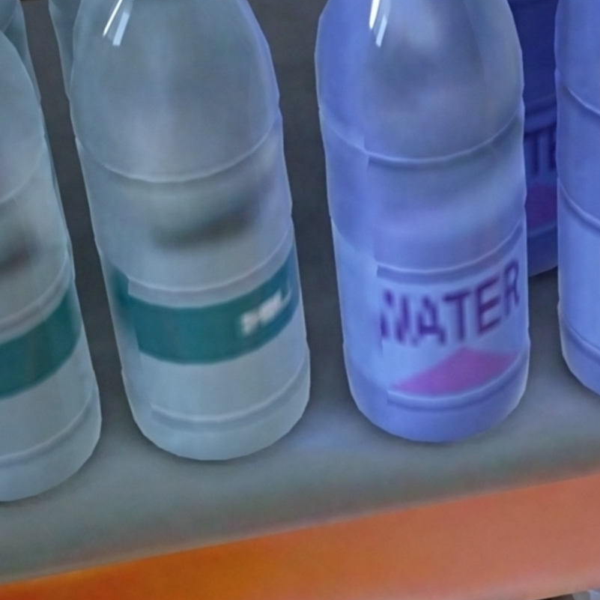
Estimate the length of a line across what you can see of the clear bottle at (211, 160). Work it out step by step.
Real span ≈ 5.9 cm
Opposite edges: (86, 185), (283, 146)
Span in the image = √((283 − 86)² + (185 − 146)²) = 201 px
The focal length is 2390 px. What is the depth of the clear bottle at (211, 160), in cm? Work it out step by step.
Distance = focal length × real span ÷ span in the image = 2390 × 5.9 ÷ 201 = 70.2 cm
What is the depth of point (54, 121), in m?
0.91
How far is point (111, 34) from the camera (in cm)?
67.0
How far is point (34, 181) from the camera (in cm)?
69.9
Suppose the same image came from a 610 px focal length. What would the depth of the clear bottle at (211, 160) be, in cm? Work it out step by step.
Distance = focal length × real span ÷ span in the image = 610 × 5.9 ÷ 201 = 17.9 cm
